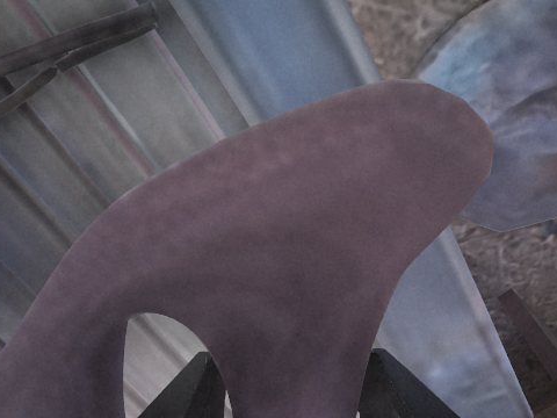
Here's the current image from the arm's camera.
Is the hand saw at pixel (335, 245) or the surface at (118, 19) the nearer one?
The hand saw at pixel (335, 245)

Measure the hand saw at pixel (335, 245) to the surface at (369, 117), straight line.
1.7 cm

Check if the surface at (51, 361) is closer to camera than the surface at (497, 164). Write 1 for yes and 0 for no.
1

